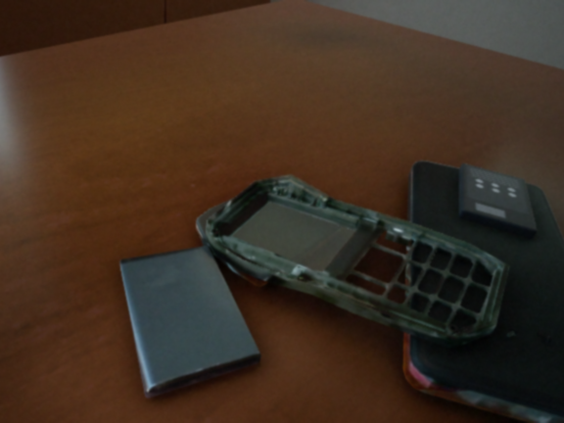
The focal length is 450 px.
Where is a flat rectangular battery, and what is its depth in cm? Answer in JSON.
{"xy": [199, 308], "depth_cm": 17.7}
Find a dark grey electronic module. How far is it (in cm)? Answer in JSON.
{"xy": [495, 210], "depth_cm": 23.0}
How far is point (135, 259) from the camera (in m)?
0.195
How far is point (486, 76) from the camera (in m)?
0.479
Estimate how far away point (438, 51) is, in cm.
53.9
